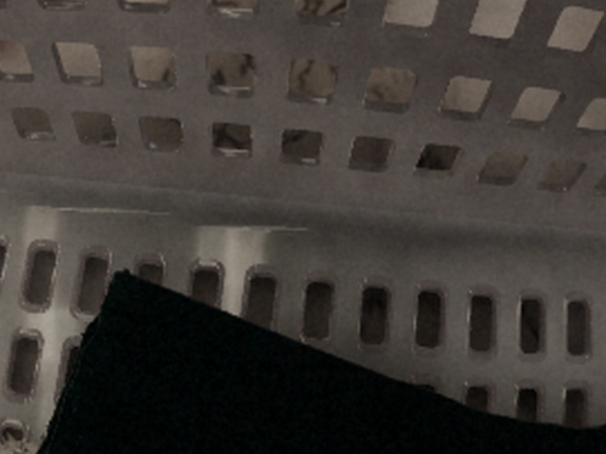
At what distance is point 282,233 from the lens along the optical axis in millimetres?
108

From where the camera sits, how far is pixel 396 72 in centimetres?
12.3

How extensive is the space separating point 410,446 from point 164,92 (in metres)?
0.063

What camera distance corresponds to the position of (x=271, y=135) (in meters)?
0.090

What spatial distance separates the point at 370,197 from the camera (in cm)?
10.2

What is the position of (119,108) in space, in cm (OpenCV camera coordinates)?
(-2.6, -1.7, 8.6)

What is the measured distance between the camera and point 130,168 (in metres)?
0.099

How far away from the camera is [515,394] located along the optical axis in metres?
0.103

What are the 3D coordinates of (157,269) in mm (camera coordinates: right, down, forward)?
(-25, 8, 108)

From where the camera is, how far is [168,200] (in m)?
0.106

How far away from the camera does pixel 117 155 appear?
0.314 feet

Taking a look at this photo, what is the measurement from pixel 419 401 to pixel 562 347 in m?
0.032

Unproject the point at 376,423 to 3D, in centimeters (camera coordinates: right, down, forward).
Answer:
(1.1, 2.9, 9.1)

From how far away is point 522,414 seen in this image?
0.348 feet
